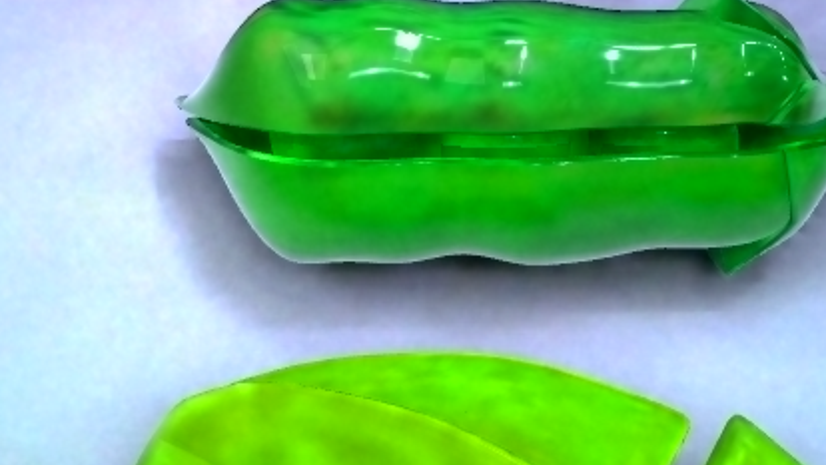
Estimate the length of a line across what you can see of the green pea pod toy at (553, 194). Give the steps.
True size: about 7.1 cm
Edges: (233, 197), (823, 192)
Apparent size = sqrt((823 - 233)^2 + (197 - 192)^2) = 590 px
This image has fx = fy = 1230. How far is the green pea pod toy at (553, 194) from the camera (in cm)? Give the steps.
Depth = focal length * true size / apparent size = 1230 * 7.1 / 590 = 14.8 cm
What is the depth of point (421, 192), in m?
0.14
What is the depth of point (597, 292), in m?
0.16
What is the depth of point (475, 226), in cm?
14.4
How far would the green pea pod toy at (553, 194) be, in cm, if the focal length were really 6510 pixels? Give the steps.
Depth = focal length * true size / apparent size = 6510 * 7.1 / 590 = 78.3 cm
